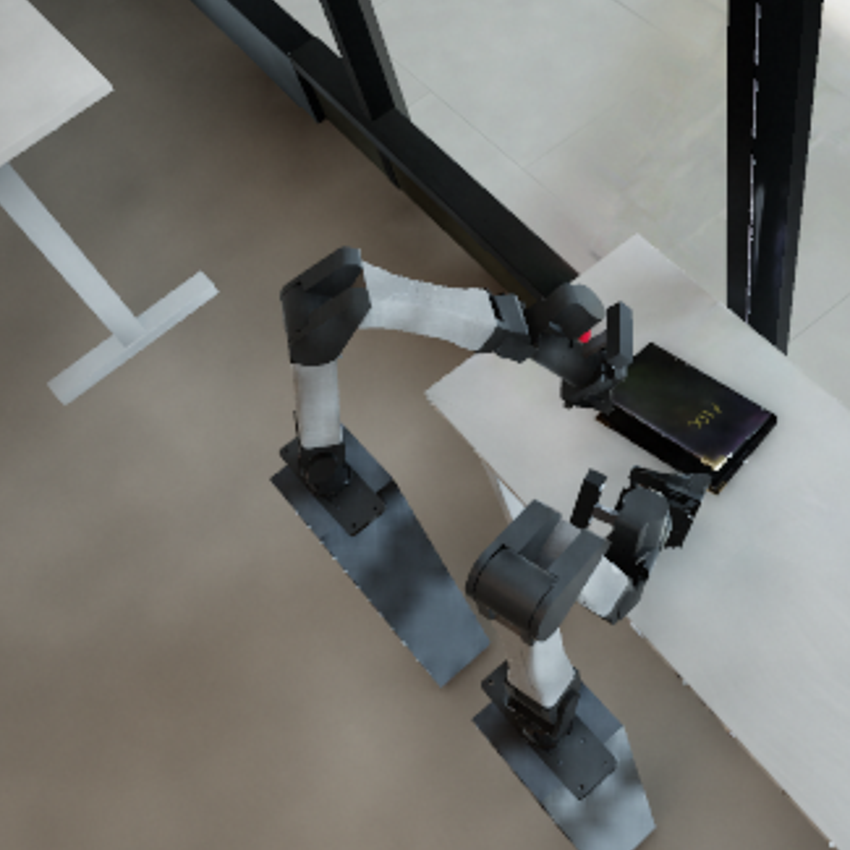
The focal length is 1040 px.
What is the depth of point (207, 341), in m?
2.763
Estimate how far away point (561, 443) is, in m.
1.575
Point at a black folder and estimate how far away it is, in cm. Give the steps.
Pixel: (694, 430)
Opposite edges: (660, 459), (713, 377)
Size in the image = sqrt((713 - 660)^2 + (459 - 377)^2) = 98 px
True size ≈ 15.1 cm
Distance from the camera = focal length * true size / size in the image = 1040 * 15.1 / 98 = 160.2 cm
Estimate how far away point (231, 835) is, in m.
2.121
